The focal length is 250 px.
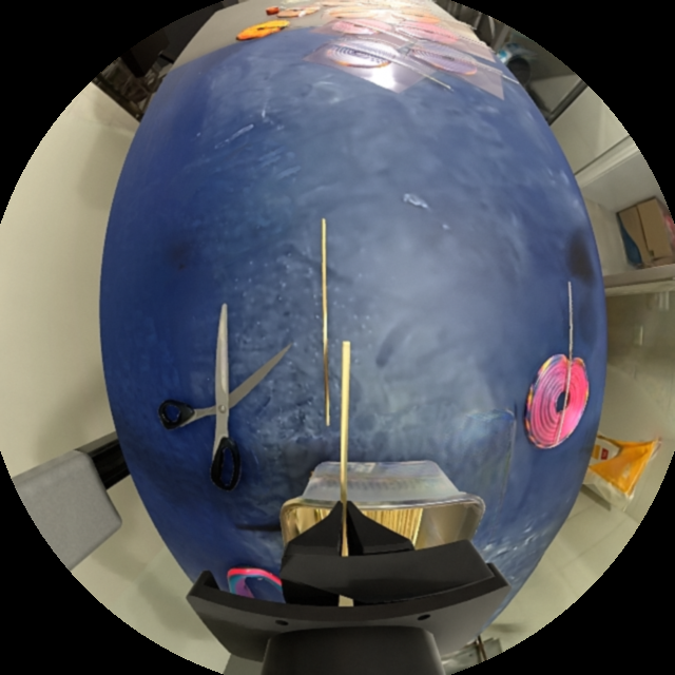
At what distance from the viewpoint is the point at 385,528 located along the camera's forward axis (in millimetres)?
81

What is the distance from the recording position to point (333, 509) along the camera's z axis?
112 millimetres

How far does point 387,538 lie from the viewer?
7.1 centimetres

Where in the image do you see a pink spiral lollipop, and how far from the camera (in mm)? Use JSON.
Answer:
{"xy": [558, 374], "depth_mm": 239}

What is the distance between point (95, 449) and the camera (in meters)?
0.32

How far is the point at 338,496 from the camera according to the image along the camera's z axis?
7.54 inches

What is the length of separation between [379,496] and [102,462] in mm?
623

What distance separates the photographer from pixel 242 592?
26.7cm

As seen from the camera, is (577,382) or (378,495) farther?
(577,382)

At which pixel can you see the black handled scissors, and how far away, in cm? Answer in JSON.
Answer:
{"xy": [222, 374], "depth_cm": 26.6}

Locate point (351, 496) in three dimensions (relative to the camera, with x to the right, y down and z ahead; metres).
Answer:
(0.013, 0.145, 0.192)

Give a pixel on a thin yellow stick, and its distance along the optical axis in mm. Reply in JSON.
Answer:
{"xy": [346, 399], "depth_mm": 121}

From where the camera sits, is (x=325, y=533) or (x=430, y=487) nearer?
(x=325, y=533)

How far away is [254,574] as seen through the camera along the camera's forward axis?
27.3cm

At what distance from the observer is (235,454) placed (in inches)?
10.42

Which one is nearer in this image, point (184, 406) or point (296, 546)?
point (296, 546)

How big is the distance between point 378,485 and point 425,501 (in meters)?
0.06

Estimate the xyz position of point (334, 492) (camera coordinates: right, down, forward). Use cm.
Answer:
(-0.2, 14.5, 19.9)

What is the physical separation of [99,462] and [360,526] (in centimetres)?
64.3

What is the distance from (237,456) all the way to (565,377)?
1.511 feet
